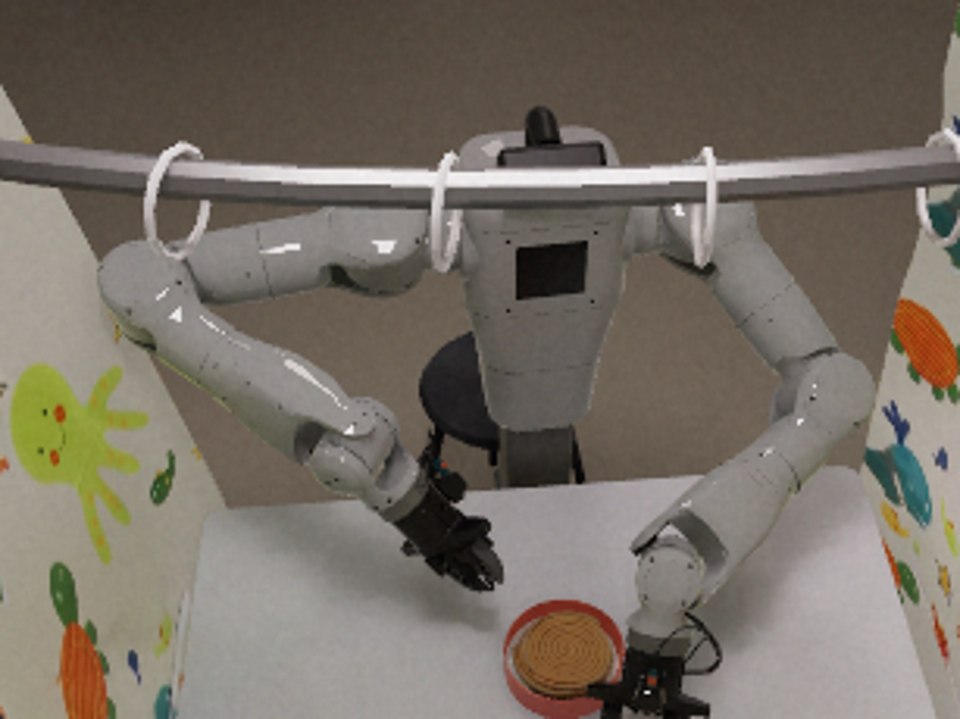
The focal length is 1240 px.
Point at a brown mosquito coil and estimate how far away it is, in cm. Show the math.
Pixel: (573, 645)
Edge pixels: (530, 668), (604, 631)
Span in pixels = √((604 - 530)² + (668 - 631)²) = 83 px
Physical span ≈ 11.3 cm
Distance = focal length · physical span / span in pixels = 1240 · 11.3 / 83 = 168.8 cm
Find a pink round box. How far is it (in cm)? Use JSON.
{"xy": [523, 698], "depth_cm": 158.9}
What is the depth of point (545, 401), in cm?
172.8
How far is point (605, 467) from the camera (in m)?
2.83
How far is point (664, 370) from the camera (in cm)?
302.9
